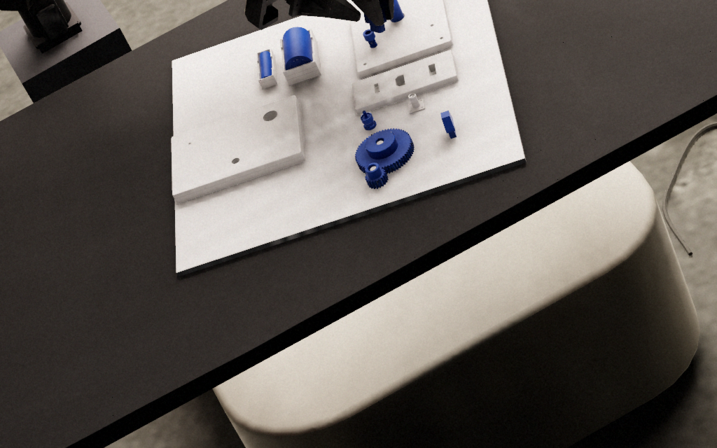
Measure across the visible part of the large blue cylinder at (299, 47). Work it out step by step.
Real size ~ 3.2 cm
Edges: (283, 49), (312, 46)
Size in pixels = sqrt((312 - 283)**2 + (49 - 46)**2) = 29 px
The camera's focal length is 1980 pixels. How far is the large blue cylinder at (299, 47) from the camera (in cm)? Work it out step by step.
Distance = focal length * real size / size in pixels = 1980 * 3.2 / 29 = 218.5 cm
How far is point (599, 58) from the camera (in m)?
2.098
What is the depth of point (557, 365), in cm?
259.3
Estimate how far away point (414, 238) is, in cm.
199.3
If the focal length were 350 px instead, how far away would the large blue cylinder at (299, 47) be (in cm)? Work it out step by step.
Distance = focal length * real size / size in pixels = 350 * 3.2 / 29 = 38.6 cm
